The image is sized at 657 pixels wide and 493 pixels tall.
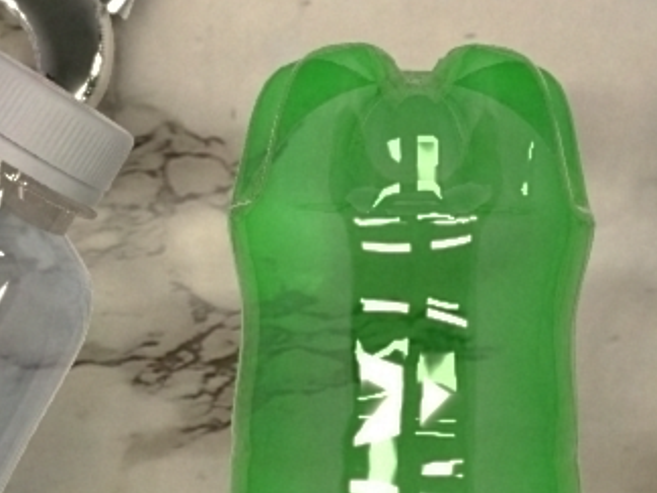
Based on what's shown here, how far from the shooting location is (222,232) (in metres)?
0.24

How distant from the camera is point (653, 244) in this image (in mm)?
237

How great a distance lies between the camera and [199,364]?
24.3 centimetres

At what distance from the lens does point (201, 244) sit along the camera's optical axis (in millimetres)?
244

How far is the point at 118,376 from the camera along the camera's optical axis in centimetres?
24.4

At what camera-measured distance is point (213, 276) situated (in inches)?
9.58

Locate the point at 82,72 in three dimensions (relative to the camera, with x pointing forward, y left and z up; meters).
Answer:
(0.236, 0.047, 0.033)

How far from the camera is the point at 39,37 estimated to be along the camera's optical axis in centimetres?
23.7

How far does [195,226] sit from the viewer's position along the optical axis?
0.800 ft

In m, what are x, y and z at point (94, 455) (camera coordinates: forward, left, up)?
(0.244, 0.047, -0.042)

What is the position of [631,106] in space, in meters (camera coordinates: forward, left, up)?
(0.238, -0.059, 0.027)

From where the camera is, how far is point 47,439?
0.804 feet

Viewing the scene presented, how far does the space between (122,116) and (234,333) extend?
4.9cm
